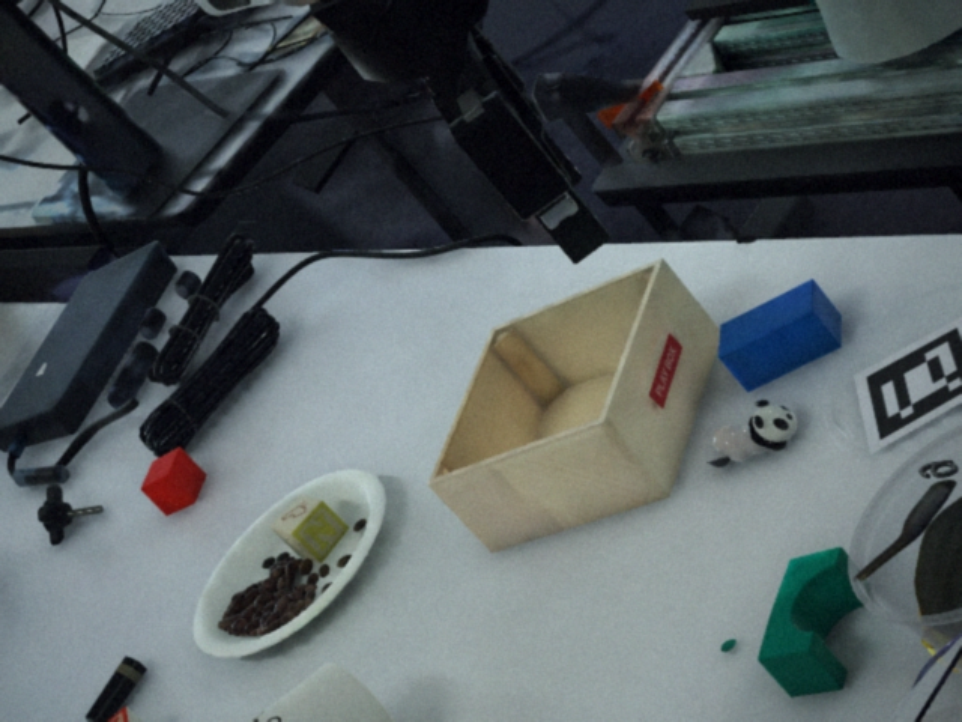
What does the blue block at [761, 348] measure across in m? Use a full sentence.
The width of the blue block at [761, 348] is 0.04 meters.
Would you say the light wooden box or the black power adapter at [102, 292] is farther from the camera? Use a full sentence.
Between the light wooden box and the black power adapter at [102, 292], the more distant from the lens is the black power adapter.
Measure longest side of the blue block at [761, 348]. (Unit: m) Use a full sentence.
The longest measurement of the blue block at [761, 348] is around 0.07 meters.
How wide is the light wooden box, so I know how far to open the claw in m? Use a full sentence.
The width across the light wooden box works out to 0.17 meters.
